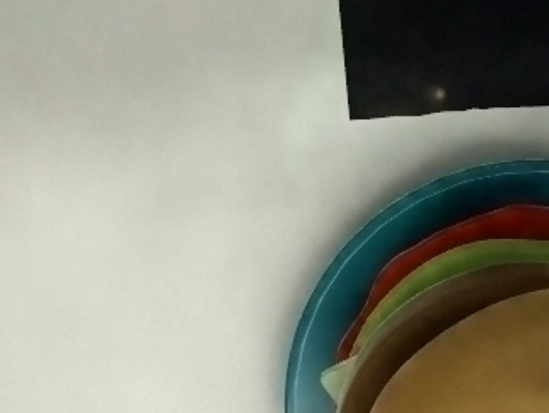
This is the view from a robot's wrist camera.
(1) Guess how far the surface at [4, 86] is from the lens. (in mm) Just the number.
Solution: 223
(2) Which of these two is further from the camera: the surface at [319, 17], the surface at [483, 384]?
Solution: surface at [319, 17]
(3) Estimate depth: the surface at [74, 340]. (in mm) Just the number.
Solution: 233
